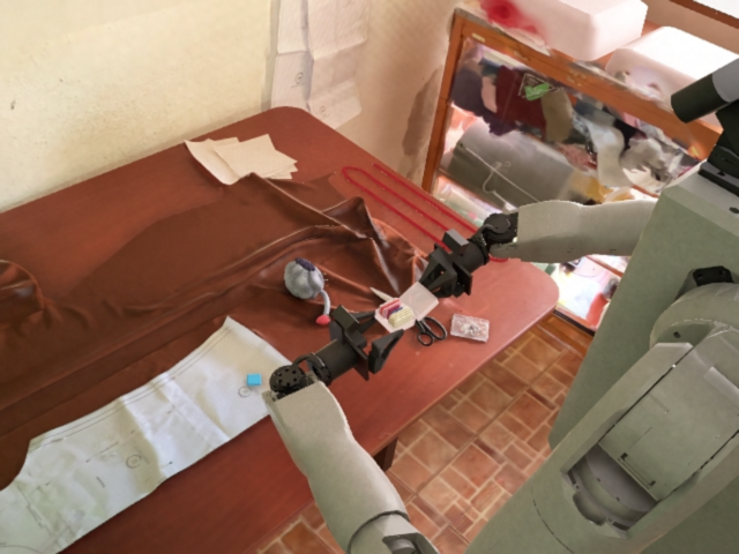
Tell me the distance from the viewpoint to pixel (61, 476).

1.22 meters.

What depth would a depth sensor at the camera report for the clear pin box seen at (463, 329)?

1.55 meters.

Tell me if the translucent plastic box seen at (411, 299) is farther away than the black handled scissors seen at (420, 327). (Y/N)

N.

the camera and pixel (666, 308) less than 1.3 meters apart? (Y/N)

Y.

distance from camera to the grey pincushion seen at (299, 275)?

1.53 meters.

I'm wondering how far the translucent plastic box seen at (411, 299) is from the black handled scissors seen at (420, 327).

0.23 meters.

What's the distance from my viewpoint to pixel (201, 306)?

1.53 meters.

